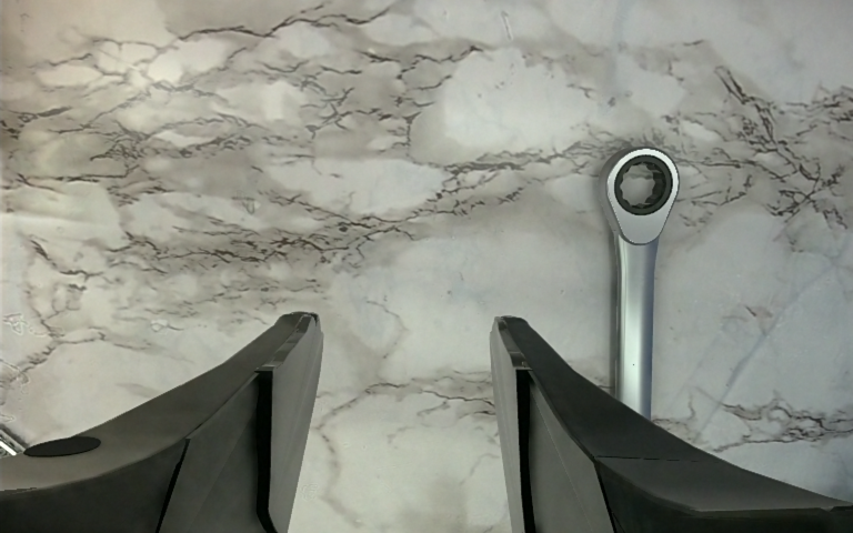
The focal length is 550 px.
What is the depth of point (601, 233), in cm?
25.1
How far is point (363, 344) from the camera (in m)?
0.254
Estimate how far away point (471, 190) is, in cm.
24.3
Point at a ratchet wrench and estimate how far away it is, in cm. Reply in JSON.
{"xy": [638, 254], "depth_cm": 24.4}
